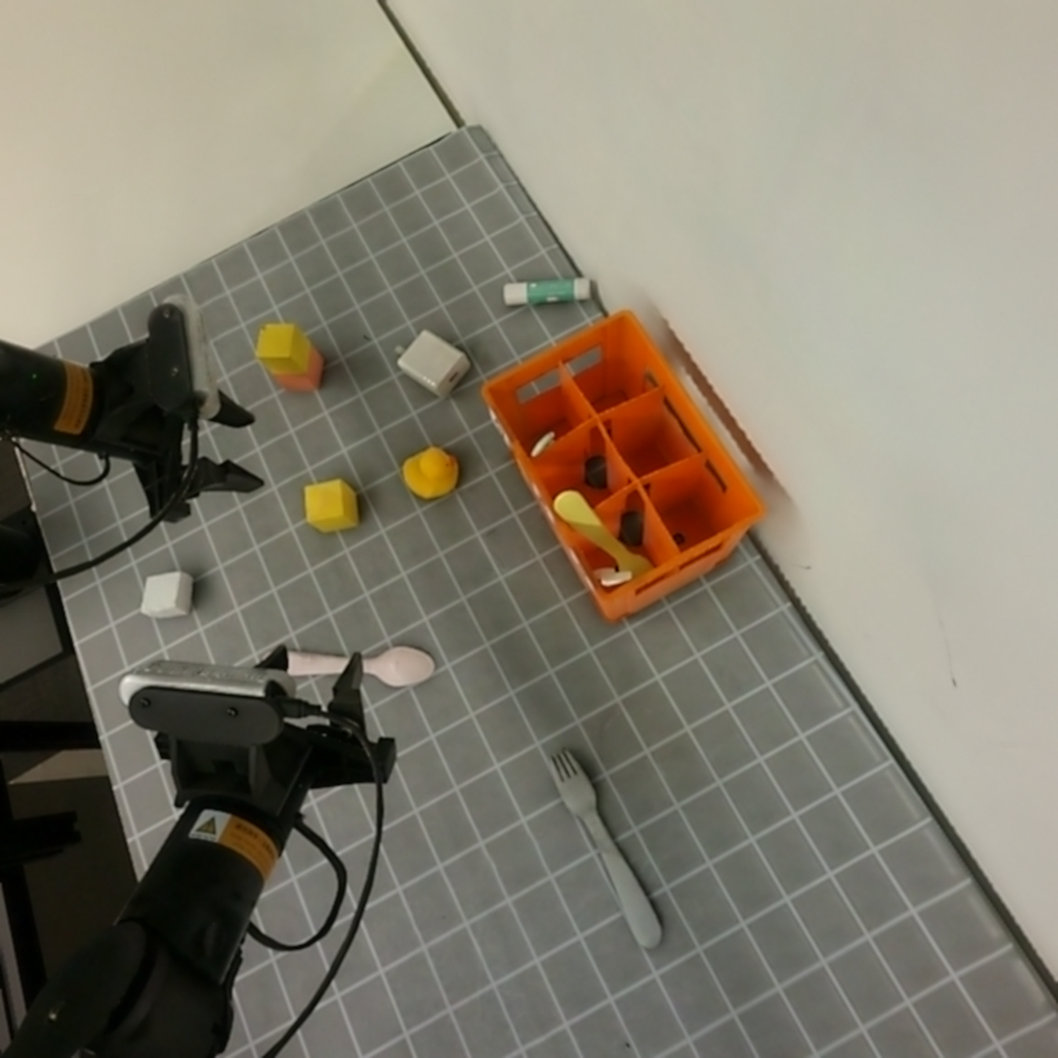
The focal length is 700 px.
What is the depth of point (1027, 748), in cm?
39.4
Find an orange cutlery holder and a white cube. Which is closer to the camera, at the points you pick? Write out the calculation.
Orange cutlery holder: at (674, 466), depth ≈ 52.5 cm
White cube: at (168, 598), depth ≈ 63.8 cm
Depths: 52.5 < 63.8
Closer to the camera: orange cutlery holder
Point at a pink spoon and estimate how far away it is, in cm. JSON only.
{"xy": [413, 668], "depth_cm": 61.3}
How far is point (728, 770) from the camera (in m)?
0.570
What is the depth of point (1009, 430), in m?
0.284
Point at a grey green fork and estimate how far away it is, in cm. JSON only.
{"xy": [577, 791], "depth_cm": 56.7}
